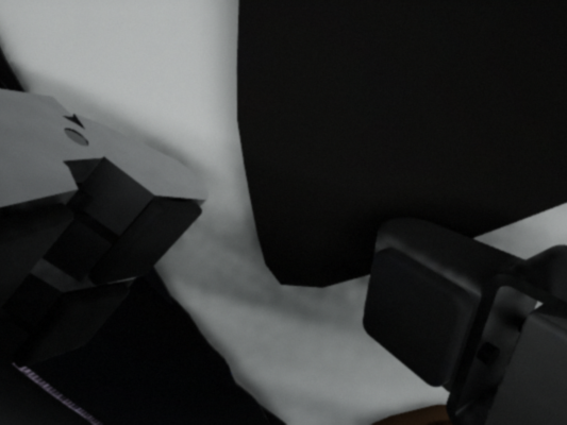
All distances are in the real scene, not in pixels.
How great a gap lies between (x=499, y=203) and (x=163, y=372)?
151mm

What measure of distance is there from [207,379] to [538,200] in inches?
6.16

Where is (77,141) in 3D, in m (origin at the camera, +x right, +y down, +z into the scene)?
(-0.031, -0.011, 0.062)

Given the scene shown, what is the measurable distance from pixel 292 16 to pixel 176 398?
7.30 inches

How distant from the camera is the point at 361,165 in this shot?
8.9cm

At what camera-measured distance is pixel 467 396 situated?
0.265 feet

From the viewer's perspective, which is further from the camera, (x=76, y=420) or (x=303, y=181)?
(x=76, y=420)

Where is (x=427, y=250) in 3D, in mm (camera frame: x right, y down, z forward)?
(28, 7, 82)

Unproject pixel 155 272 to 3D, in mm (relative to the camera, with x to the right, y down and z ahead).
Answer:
(-45, 21, 142)

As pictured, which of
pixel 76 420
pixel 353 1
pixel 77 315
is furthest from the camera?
pixel 76 420

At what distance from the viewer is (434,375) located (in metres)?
0.078

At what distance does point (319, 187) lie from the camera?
3.75 inches

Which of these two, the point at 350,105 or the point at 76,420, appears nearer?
the point at 350,105

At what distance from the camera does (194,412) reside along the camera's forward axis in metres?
0.208

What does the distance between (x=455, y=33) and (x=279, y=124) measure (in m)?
0.034

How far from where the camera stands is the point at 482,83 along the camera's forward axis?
7.3 centimetres

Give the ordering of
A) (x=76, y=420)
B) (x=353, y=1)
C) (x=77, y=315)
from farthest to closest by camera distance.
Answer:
(x=76, y=420) → (x=77, y=315) → (x=353, y=1)

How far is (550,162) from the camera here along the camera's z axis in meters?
0.087

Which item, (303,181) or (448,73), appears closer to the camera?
(448,73)

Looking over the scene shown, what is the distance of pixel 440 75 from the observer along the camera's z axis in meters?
0.072

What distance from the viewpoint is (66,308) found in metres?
0.079

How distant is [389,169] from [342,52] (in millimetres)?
29
